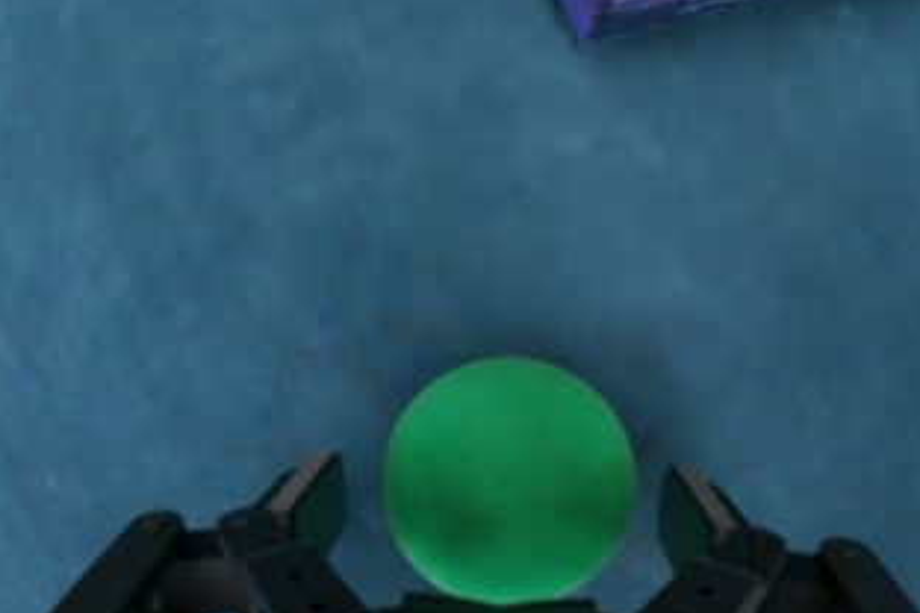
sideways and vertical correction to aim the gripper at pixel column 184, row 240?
0.101 meters left; 0.070 meters up
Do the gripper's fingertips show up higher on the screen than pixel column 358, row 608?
yes
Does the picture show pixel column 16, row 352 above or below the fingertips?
above
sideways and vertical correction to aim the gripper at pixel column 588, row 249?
0.024 meters right; 0.063 meters up
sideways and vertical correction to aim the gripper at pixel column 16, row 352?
0.193 meters left; 0.034 meters up
